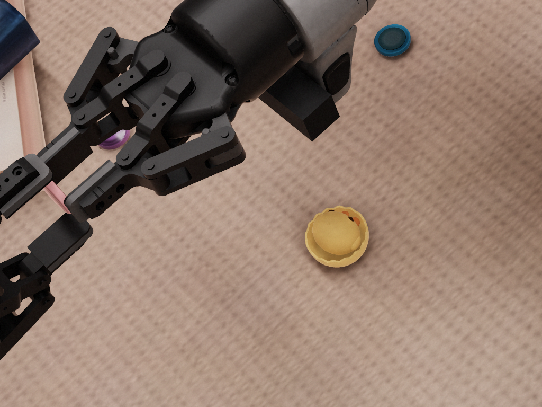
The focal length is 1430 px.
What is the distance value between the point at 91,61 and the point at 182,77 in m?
0.070

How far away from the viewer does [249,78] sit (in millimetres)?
858

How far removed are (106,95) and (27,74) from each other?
0.333 m

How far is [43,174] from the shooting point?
82.4 cm

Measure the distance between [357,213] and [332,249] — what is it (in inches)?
1.41

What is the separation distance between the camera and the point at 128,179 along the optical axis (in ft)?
2.788

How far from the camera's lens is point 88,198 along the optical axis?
844 millimetres

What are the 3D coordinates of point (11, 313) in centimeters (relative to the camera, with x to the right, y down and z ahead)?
(-16.1, 6.8, 88.7)

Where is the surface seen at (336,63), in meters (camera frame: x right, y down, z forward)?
(0.042, -0.089, 0.912)

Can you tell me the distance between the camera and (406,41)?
112.0cm

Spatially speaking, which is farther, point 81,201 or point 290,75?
point 290,75

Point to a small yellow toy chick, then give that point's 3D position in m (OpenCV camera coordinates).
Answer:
(330, 228), at (0.042, 0.018, 1.015)

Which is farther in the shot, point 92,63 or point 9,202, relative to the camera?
point 92,63

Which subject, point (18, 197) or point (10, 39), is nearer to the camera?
point (18, 197)

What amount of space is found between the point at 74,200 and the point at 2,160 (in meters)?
0.295

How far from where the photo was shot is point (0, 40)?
1141 millimetres

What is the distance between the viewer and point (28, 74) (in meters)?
1.183

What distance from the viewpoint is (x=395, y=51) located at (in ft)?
3.670
